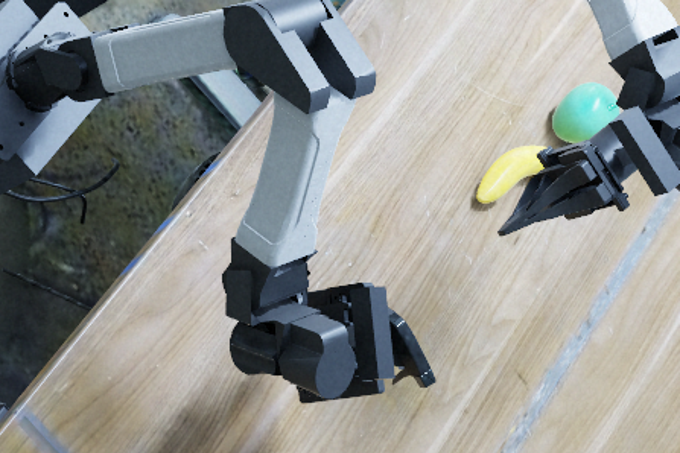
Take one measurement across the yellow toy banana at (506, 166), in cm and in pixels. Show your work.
True size ≈ 3.5 cm
Edges: (500, 157), (517, 182)
Size in the image = √((517 - 500)² + (182 - 157)²) = 30 px
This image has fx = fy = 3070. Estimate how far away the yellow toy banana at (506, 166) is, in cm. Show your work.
Depth = focal length · true size / size in the image = 3070 · 3.5 / 30 = 358.2 cm
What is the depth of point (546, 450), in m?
3.482
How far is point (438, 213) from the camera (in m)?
3.471
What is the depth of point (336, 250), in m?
3.358
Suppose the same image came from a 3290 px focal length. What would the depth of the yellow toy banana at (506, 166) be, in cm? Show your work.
Depth = focal length · true size / size in the image = 3290 · 3.5 / 30 = 383.8 cm
